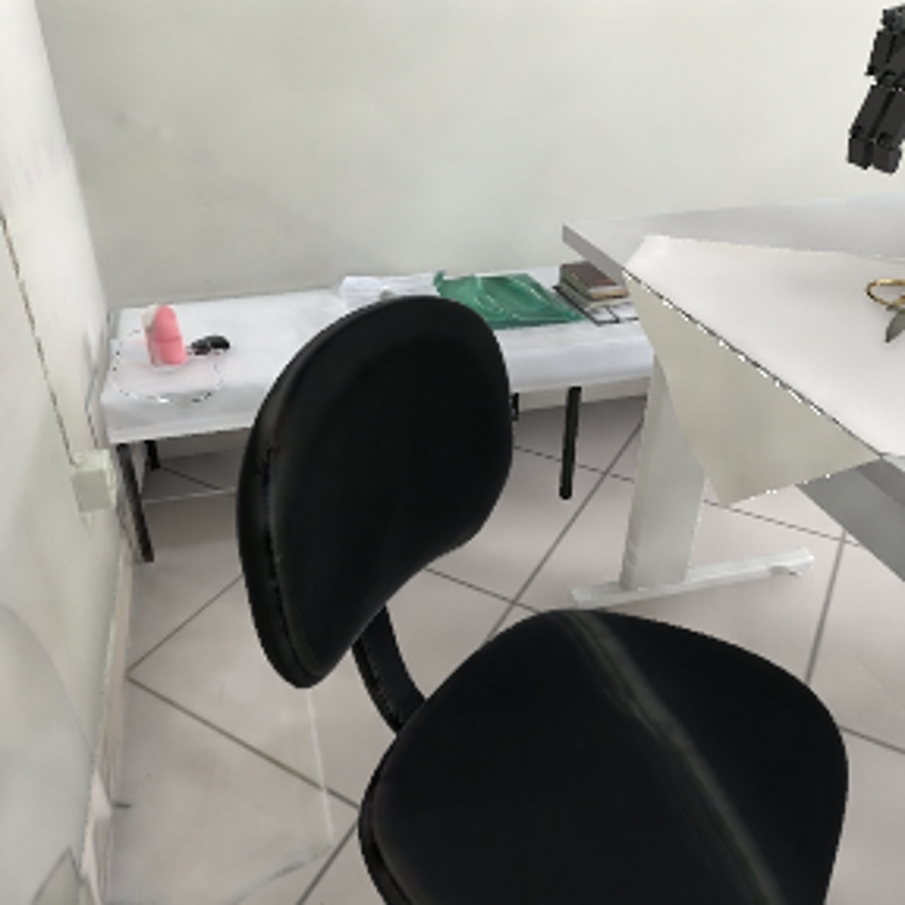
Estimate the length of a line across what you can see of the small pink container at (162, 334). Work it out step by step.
Real size ≈ 11.7 cm
Endpoints: (156, 305), (170, 367)
Size in pixels = √((170 − 156)² + (367 − 305)²) = 64 px
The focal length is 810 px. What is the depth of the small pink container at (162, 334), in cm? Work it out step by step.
Distance = focal length × real size ÷ size in pixels = 810 × 11.7 ÷ 64 = 148.1 cm
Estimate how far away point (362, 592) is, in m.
0.680
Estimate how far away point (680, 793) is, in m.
0.668
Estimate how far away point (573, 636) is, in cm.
83.0
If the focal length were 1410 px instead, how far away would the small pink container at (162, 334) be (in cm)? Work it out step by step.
Distance = focal length × real size ÷ size in pixels = 1410 × 11.7 ÷ 64 = 257.8 cm
